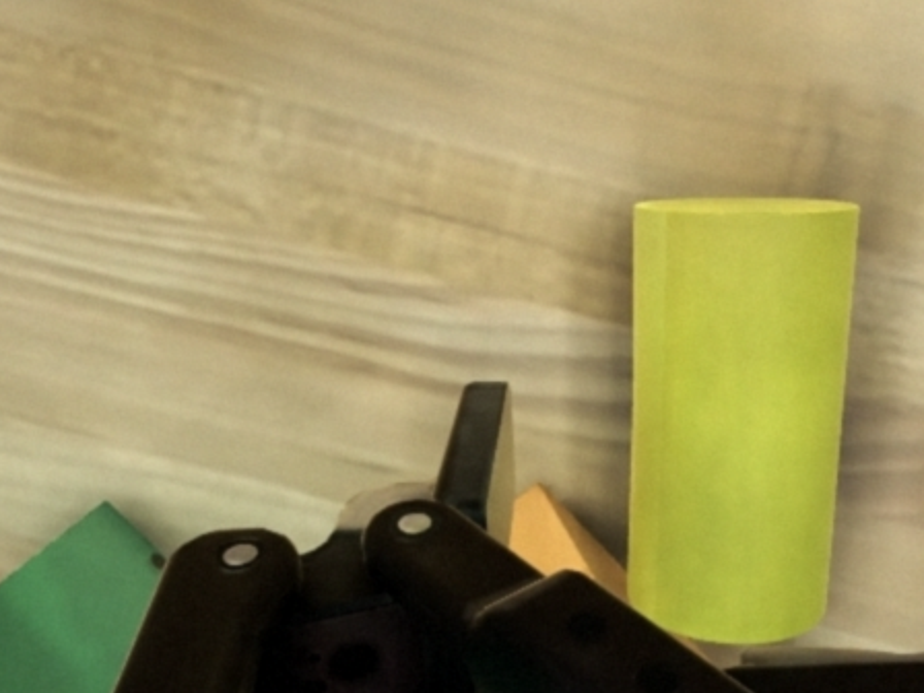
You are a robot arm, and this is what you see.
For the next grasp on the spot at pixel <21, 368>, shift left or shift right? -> left
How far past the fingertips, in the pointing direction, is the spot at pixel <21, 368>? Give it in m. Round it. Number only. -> 0.03
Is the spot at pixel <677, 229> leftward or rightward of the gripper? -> left
